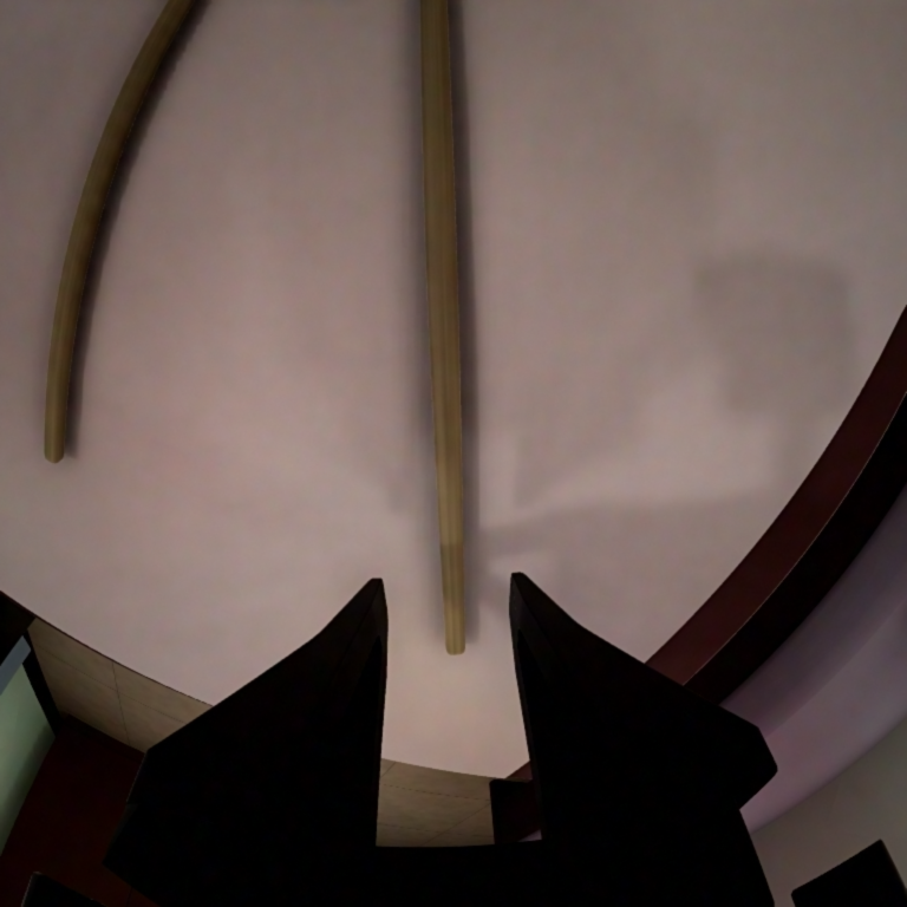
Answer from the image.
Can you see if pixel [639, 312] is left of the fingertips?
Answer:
No
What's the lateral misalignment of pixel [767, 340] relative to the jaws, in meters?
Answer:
0.095 meters right
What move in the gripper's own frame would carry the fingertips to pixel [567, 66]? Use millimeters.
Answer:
29 millimeters right / 131 millimeters up / 23 millimeters forward
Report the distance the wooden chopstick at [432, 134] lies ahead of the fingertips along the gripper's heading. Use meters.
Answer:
0.016 meters
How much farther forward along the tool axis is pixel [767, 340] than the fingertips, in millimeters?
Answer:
24 millimeters
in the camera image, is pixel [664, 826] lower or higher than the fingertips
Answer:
Lower
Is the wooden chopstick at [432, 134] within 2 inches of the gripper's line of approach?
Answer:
No
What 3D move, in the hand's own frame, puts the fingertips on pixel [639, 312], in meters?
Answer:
0.050 meters right / 0.068 meters up / 0.024 meters forward
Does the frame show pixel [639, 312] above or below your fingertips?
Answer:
Above
